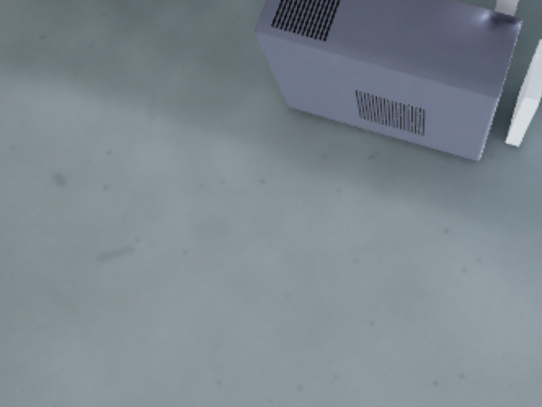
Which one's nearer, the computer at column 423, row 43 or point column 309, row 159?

computer at column 423, row 43

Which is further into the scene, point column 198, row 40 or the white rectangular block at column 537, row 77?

point column 198, row 40

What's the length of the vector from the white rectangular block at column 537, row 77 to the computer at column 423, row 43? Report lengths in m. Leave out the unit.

0.27

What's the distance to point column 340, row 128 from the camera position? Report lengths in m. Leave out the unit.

1.80

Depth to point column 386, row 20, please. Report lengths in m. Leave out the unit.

1.39

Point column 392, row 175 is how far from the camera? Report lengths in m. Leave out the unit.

1.75

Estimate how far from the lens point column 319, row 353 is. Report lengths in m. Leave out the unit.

1.68

